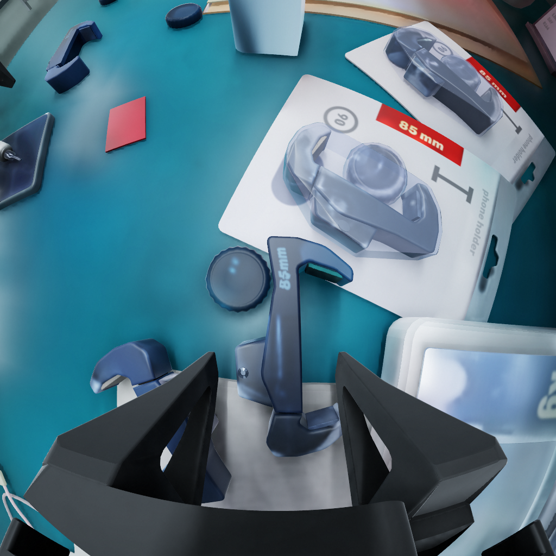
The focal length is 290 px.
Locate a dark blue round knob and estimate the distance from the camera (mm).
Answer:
[238, 284], 135 mm

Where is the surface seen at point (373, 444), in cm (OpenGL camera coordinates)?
(3.5, -6.0, -8.7)

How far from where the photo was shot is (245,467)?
128 mm

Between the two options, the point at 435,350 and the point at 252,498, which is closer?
the point at 435,350

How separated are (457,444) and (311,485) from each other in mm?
117

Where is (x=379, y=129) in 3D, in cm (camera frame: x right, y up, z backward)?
(6.1, 9.0, -15.0)

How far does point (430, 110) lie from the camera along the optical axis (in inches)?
6.04

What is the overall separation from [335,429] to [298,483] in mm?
53

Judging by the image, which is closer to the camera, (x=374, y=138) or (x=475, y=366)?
(x=475, y=366)

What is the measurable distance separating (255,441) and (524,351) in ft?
0.44

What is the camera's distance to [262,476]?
12.7 cm

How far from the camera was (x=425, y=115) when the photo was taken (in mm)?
153

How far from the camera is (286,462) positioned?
12.8 centimetres

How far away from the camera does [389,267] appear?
0.469 ft

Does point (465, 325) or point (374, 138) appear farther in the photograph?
point (374, 138)

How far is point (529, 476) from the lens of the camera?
0.07m

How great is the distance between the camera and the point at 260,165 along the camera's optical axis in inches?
5.88

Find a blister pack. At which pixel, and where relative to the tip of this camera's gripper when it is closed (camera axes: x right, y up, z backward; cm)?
(396, 195), offset (5.7, 7.5, -0.8)

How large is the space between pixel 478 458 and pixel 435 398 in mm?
67
